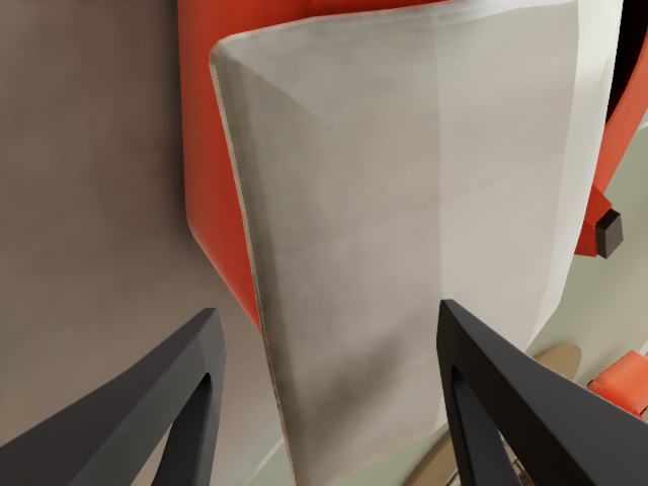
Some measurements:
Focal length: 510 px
Query: Would you say point (0, 44) is left or right of the gripper?
Result: left
Query: What's the approach-axis offset to point (548, 258) from the fingertips in inches? Round it. Just the number.
Result: 1
Query: Can you see if point (548, 258) is left of the fingertips? Yes or no?
Result: No.
